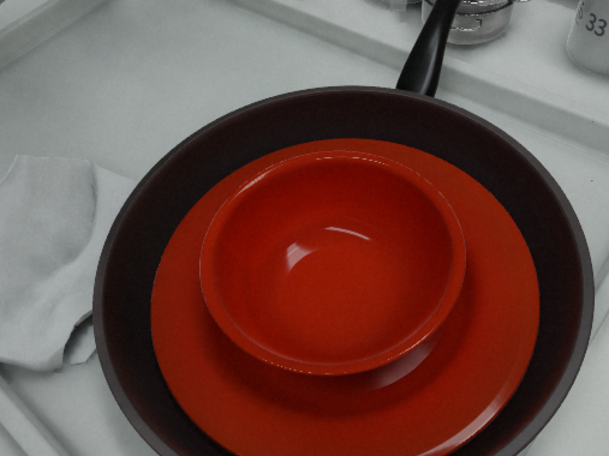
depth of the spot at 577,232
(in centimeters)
~33.7 cm.
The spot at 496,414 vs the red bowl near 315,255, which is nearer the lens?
The spot at 496,414.
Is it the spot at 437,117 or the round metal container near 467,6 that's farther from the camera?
The round metal container near 467,6.
